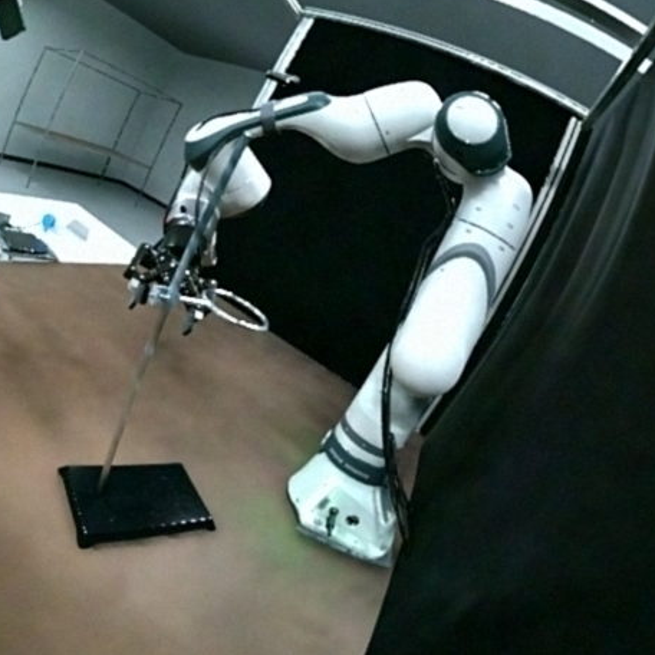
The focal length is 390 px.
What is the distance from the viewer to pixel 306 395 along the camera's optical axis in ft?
3.604

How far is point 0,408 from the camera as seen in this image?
0.445 meters

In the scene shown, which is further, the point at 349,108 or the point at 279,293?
the point at 279,293

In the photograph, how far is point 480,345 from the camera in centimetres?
118.2

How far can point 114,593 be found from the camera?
12.95 inches

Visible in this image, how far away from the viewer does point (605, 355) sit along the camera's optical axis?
1.329 ft

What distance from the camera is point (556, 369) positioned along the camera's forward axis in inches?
21.03

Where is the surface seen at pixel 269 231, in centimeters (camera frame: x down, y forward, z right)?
(-35.7, 142.2, -21.4)

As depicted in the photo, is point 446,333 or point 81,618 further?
point 446,333

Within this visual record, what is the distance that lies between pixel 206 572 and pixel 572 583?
0.429 metres

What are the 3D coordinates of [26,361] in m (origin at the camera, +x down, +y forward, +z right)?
(0.068, 0.570, -0.550)

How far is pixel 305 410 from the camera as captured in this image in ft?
3.331

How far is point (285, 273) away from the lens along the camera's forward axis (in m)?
1.417

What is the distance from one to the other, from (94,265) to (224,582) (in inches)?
42.44

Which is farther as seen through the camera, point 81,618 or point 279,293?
point 279,293

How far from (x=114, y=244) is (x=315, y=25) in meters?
1.233

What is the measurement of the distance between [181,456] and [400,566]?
429mm
